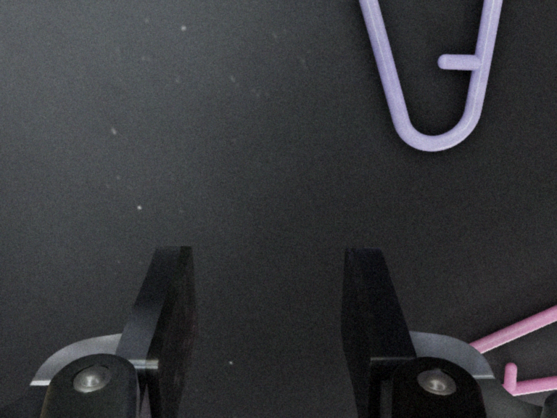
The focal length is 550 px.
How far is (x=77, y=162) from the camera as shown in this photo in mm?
240

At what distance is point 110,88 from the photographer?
0.745 feet

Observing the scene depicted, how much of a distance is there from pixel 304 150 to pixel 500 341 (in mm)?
144

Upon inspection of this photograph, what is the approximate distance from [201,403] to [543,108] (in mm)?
225

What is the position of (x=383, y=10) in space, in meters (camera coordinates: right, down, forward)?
(0.042, -0.079, 0.218)

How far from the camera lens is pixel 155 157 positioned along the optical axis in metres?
0.240

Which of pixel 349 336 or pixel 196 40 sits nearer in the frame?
pixel 349 336

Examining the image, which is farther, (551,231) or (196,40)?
(551,231)

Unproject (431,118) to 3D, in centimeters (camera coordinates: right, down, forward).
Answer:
(6.6, -3.9, 23.8)

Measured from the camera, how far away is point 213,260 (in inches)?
10.35

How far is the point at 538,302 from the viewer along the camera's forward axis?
28.0 centimetres

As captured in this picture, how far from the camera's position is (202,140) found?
23.8 centimetres

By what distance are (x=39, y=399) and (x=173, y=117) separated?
0.168 m

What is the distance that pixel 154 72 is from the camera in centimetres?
22.5

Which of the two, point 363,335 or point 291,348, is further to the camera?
point 291,348

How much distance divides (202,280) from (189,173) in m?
0.056

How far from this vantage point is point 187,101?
0.231m
